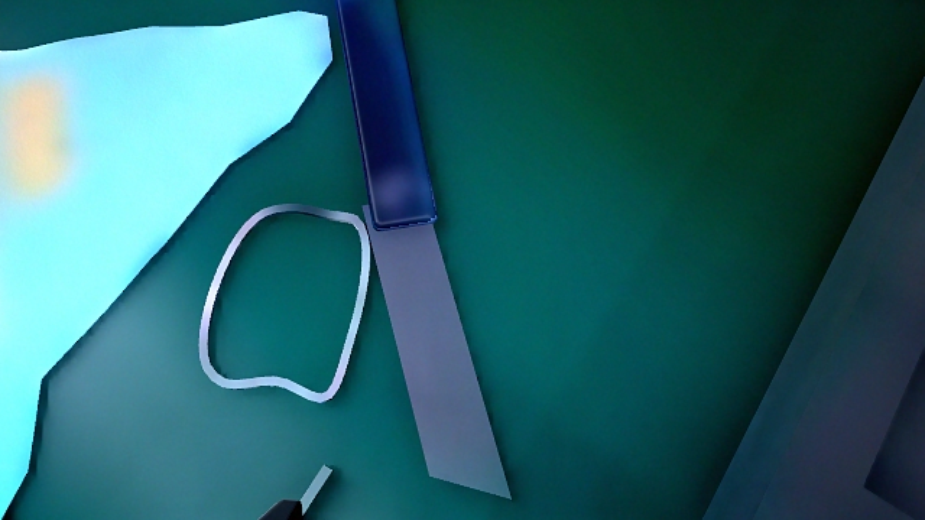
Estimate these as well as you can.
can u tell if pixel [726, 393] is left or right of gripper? right
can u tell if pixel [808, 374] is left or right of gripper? right
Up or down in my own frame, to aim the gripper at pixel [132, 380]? down
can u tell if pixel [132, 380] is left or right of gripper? left
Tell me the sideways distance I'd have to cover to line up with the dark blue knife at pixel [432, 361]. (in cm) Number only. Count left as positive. 0.8
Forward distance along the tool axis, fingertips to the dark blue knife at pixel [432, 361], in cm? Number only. 6.1
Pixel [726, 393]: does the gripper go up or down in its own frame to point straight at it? down
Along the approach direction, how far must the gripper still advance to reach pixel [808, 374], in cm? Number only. 3.5
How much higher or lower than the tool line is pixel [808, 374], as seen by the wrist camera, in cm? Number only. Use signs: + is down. -0.7
